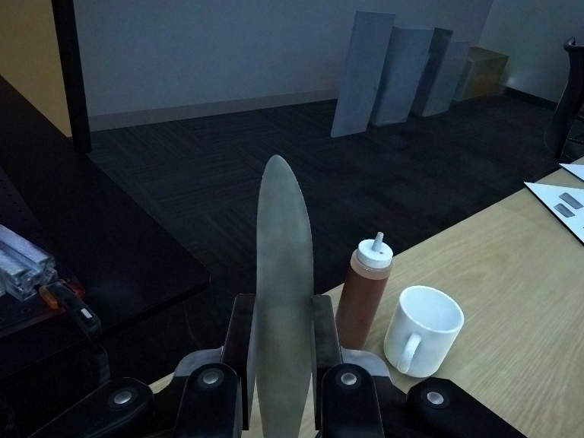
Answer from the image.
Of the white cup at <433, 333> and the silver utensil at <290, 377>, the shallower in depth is the silver utensil.
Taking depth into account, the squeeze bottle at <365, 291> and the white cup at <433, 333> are 89 mm apart.
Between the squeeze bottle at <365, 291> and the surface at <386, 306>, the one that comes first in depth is the squeeze bottle at <365, 291>.
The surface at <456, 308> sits 514 mm from the camera.
